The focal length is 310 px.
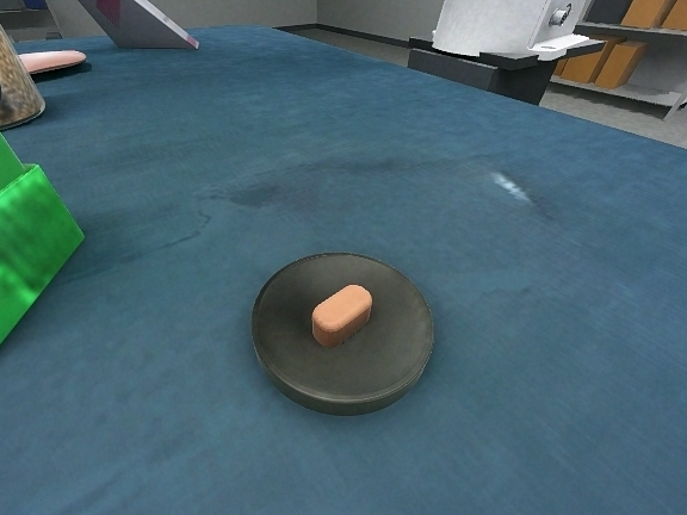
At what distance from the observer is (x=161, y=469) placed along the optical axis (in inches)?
2.86

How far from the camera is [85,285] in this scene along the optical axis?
11.2cm

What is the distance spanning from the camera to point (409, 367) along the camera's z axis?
0.089 m

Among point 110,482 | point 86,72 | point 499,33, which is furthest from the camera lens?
point 499,33

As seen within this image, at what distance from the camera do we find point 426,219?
0.155m

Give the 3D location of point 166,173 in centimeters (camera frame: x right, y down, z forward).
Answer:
(-10.5, -4.9, 17.6)

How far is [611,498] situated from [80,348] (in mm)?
148

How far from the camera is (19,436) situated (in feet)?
0.243

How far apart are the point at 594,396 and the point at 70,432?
0.144 metres

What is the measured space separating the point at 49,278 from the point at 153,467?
0.288 feet

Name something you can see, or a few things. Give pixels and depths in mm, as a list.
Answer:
- dark grey pot lid (302, 320): 104 mm

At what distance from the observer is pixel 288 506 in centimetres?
7.0

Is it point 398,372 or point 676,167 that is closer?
point 398,372

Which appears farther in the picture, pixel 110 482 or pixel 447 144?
pixel 447 144

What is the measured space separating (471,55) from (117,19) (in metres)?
0.467

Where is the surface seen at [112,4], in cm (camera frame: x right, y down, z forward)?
(-30.0, -32.7, 37.9)

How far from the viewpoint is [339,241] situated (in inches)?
5.50

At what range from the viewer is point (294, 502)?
0.233 feet
